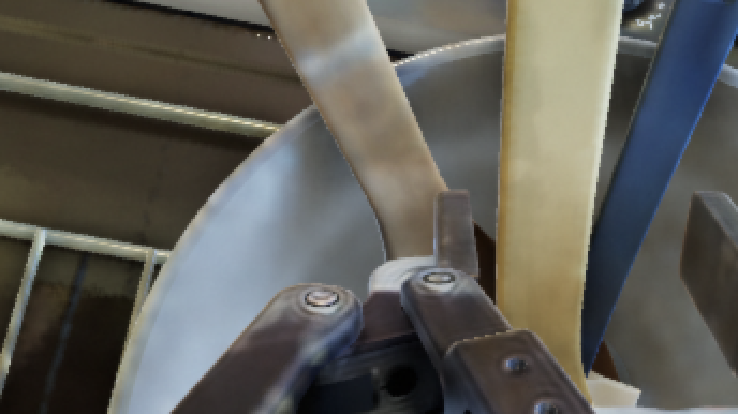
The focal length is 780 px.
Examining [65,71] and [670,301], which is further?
[65,71]

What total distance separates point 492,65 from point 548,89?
17 millimetres

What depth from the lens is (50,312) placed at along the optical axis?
1.067 ft

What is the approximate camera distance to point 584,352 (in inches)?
8.33

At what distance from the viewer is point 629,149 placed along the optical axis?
181mm

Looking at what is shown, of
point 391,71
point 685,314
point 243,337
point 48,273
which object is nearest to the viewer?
point 243,337

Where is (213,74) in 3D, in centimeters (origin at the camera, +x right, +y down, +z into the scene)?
(-6.5, -5.7, 33.9)

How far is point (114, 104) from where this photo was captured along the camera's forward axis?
1.047 feet

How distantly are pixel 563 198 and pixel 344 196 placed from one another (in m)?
0.06

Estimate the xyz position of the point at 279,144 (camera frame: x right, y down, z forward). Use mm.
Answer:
(-20, -14, 179)

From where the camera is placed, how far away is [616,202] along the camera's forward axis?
188 millimetres

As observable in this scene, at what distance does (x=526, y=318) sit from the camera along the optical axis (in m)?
0.20

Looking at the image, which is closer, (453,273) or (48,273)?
(453,273)

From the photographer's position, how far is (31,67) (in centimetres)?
34.6

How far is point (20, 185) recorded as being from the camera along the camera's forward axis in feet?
1.10

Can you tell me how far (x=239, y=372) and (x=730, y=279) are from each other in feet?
0.30

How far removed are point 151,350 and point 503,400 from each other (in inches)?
4.23
